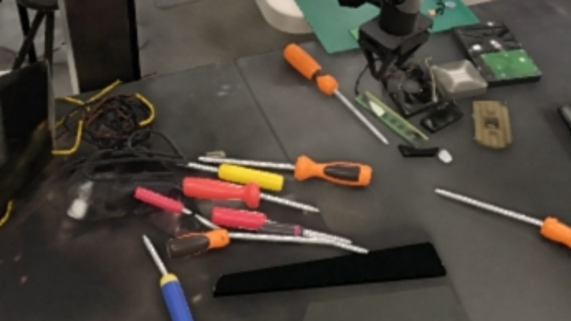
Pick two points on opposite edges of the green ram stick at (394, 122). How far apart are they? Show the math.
Actual size: about 13.1 cm
Endpoints: (360, 96), (422, 143)
Size in the image = sqrt((422 - 360)^2 + (143 - 96)^2) = 78 px
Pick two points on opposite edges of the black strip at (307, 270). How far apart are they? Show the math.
Actual size: about 30.6 cm
Endpoints: (218, 279), (439, 259)
Size in the image = sqrt((439 - 218)^2 + (279 - 259)^2) = 222 px
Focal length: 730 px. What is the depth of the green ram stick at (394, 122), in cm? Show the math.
Depth = focal length * actual size / size in the image = 730 * 13.1 / 78 = 122.6 cm
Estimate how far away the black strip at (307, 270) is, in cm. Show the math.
Depth = focal length * actual size / size in the image = 730 * 30.6 / 222 = 100.6 cm
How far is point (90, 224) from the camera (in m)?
1.056
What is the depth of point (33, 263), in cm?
101.0
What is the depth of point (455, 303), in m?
0.959
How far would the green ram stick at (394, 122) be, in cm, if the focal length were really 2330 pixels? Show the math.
Depth = focal length * actual size / size in the image = 2330 * 13.1 / 78 = 391.3 cm
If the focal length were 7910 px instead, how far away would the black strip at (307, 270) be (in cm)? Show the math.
Depth = focal length * actual size / size in the image = 7910 * 30.6 / 222 = 1090.3 cm
